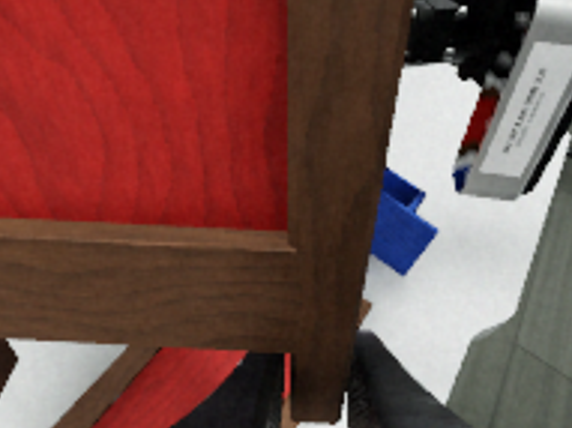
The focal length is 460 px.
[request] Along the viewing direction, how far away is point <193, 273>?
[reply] 82 mm
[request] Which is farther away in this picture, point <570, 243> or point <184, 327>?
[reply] Point <570, 243>
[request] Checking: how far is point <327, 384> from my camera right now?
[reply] 105 mm
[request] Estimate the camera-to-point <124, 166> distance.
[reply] 72 mm
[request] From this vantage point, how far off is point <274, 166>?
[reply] 71 mm
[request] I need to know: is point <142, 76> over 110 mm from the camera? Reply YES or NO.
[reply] NO
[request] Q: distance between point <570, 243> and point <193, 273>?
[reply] 2031 mm
